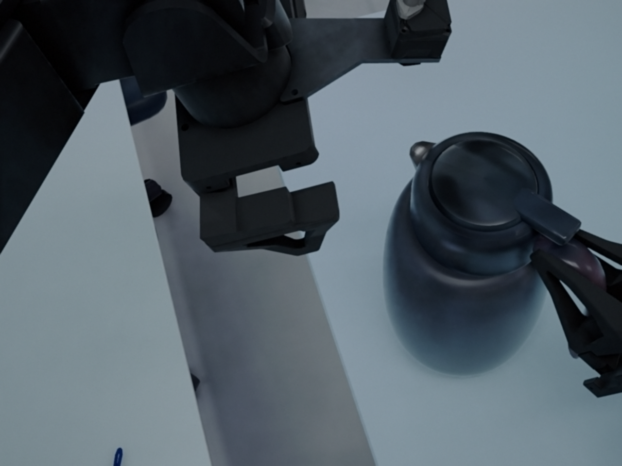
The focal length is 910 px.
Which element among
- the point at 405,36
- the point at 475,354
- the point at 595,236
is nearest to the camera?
the point at 405,36

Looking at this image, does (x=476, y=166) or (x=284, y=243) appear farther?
(x=476, y=166)

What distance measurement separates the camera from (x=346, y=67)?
426mm

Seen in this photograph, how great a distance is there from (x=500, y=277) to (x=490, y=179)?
0.07 meters

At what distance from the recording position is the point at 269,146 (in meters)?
0.42

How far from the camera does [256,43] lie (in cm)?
38.7

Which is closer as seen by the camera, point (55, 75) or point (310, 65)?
point (55, 75)

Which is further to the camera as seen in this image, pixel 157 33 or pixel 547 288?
pixel 547 288

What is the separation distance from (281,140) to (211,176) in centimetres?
3.7

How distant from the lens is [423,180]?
0.63 meters

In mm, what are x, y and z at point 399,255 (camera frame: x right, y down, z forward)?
(65, 16, 666)

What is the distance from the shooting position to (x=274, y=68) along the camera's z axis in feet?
1.37

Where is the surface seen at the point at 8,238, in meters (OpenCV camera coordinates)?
(-0.121, 0.002, 0.365)

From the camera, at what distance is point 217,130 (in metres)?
0.44

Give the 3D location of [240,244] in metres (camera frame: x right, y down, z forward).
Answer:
(-0.034, 0.006, 0.444)

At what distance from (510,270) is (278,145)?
27.5 cm

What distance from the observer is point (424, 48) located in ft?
1.39

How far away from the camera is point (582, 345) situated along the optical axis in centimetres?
62.7

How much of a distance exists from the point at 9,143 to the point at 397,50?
0.18 metres

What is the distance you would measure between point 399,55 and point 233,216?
109 millimetres

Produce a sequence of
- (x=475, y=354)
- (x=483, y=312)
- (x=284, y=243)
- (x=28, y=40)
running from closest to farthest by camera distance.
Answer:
(x=28, y=40) → (x=284, y=243) → (x=483, y=312) → (x=475, y=354)

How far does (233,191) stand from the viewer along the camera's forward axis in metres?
0.45

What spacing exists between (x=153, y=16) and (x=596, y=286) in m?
0.37
